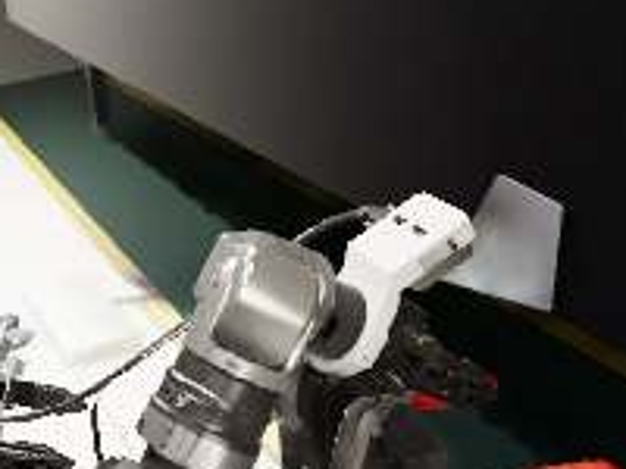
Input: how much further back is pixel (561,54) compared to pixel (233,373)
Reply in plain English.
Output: Around 0.104 m, I think.
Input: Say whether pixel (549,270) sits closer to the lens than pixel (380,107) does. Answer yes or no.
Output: yes
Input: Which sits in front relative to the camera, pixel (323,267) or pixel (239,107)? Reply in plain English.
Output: The nearer one is pixel (323,267).
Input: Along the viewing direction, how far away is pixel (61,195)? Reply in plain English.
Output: Pixel (61,195) sits about 1.763 m away.
